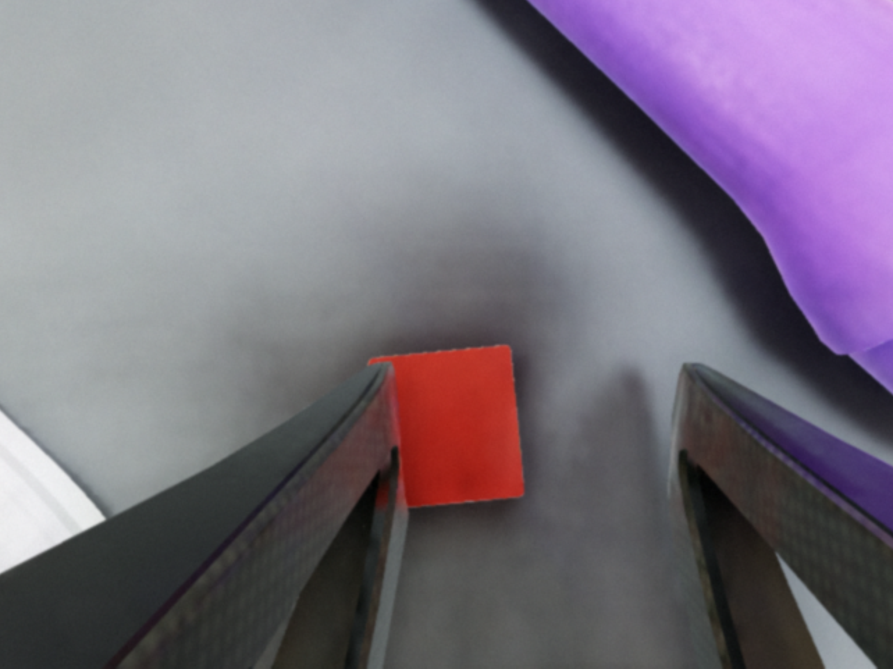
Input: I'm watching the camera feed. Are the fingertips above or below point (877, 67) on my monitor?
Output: Below
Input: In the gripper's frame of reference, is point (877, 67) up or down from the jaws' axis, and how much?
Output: 44 millimetres up
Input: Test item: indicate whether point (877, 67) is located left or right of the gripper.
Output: Right
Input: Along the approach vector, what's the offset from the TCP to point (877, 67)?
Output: 14 millimetres
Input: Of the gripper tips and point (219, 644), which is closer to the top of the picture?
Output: The gripper tips
